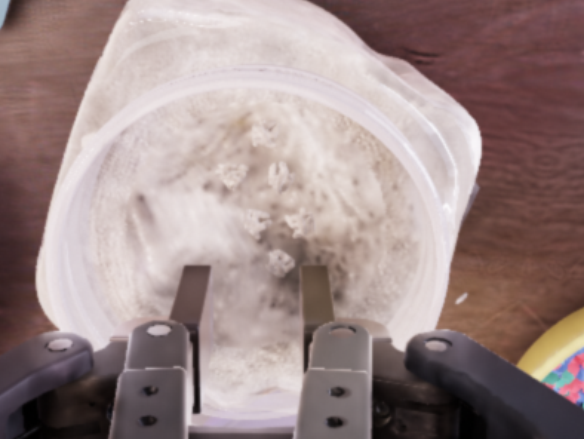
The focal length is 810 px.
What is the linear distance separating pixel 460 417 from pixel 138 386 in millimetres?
69

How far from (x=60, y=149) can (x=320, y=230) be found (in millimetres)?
153

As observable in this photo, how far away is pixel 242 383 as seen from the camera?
217 millimetres

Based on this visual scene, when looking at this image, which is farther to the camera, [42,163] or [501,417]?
[42,163]

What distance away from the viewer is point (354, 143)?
200 mm

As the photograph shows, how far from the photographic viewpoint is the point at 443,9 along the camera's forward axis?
1.002 feet

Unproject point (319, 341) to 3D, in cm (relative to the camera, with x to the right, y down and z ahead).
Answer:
(0.5, 2.4, 16.1)

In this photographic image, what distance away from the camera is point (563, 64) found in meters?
0.313

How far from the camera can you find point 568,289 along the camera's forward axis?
343mm

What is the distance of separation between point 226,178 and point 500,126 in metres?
0.155

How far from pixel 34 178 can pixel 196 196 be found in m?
0.144

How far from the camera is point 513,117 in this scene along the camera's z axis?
0.319 metres

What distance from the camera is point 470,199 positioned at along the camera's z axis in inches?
8.62

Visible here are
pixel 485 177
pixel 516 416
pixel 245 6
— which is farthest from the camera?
pixel 485 177

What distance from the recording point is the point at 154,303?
0.672ft

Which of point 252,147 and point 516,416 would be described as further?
point 252,147

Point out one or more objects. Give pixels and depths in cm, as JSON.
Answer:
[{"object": "yellow bowl", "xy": [559, 350], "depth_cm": 27.9}]

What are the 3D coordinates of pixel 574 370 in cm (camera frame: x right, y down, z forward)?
(11.0, 5.8, 32.2)
